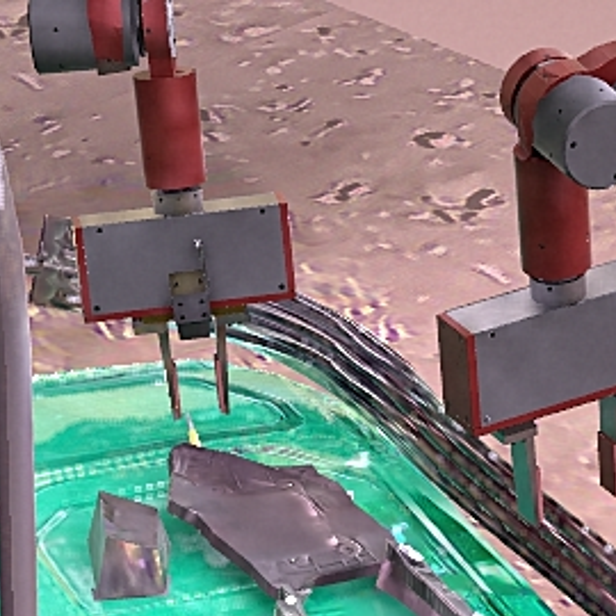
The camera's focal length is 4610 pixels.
* **the dark grey box grasp width (m):** 0.06
